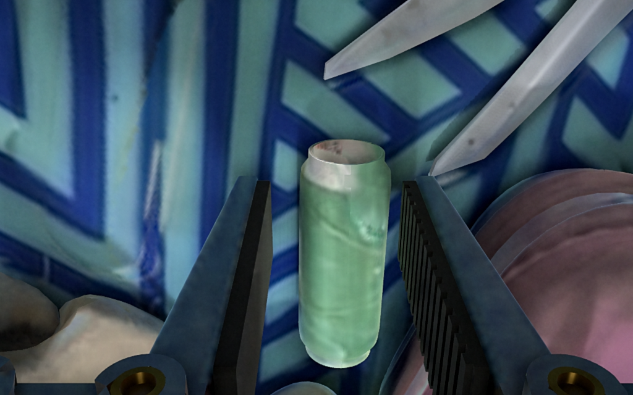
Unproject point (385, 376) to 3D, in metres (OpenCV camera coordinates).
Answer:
(0.020, 0.052, 0.167)

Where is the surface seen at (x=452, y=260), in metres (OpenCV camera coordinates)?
(0.023, 0.011, 0.098)

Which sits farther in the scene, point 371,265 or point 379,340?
point 379,340

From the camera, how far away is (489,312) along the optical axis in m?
0.084

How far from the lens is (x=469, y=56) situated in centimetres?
13.9

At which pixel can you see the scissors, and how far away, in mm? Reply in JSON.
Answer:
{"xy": [574, 43], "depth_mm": 135}

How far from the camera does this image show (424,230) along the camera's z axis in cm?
10.9

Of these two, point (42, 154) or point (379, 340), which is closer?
point (42, 154)

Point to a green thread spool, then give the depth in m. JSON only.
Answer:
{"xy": [329, 323], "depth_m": 0.141}

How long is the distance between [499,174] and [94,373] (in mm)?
113

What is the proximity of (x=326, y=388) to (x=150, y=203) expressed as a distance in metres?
0.071

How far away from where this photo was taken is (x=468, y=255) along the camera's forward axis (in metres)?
0.099

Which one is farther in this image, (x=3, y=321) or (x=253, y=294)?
(x=3, y=321)

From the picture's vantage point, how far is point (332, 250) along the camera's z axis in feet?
0.434

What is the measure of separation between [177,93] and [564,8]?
0.308 feet

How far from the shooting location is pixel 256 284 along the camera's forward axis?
0.100m

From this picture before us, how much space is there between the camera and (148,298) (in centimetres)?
15.7

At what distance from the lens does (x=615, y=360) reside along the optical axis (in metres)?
0.123

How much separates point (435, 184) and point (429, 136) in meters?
0.024
